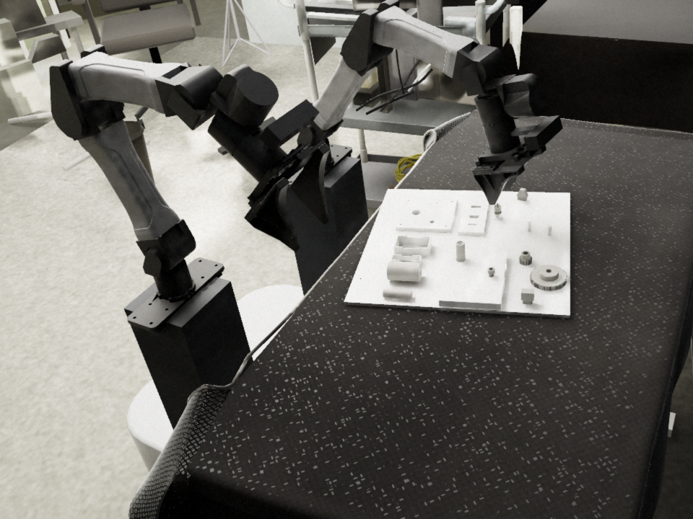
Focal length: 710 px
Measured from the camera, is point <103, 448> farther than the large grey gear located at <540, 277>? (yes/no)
Yes.

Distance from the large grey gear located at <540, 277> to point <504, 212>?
0.24 m.

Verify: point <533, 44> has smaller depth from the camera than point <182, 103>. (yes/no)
No.

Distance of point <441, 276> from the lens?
1.27 m.

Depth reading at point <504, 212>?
1.41 m.

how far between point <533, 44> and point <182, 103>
1.68 m.

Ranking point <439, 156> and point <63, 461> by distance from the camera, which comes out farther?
Point <63, 461>.

